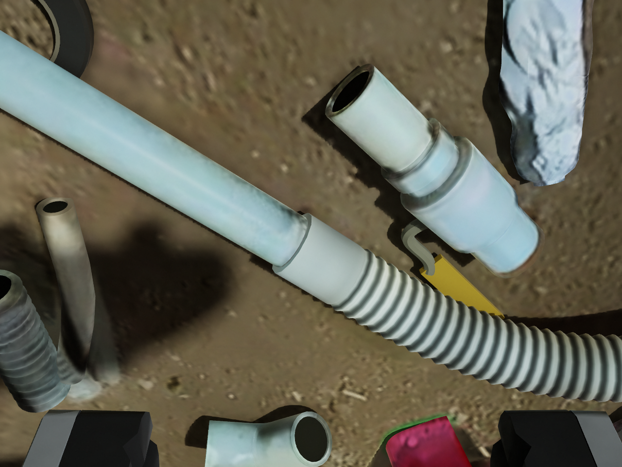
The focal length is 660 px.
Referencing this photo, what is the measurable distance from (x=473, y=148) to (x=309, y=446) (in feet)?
0.75

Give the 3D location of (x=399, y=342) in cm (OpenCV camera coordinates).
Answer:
(4.7, 5.7, 34.7)

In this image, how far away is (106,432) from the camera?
3.68 inches

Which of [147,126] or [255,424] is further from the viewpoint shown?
[255,424]

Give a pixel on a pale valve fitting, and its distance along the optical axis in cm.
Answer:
(461, 185), 29.7 cm

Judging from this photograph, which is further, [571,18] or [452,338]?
[452,338]

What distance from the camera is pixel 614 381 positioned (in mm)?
343

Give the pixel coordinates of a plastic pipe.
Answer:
(243,207)

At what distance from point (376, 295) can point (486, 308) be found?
0.283ft

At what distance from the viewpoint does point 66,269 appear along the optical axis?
14.26 inches

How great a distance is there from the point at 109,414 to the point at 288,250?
226 millimetres

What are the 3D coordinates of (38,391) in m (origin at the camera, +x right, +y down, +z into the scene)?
(-0.171, 0.099, 0.414)

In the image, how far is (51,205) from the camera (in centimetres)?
35.1

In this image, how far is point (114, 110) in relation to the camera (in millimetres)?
292

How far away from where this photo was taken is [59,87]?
28.2cm

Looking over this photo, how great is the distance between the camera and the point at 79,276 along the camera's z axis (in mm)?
368

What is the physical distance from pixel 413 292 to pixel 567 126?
0.358 ft

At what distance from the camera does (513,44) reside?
0.28 meters

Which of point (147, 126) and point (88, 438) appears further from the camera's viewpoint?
point (147, 126)
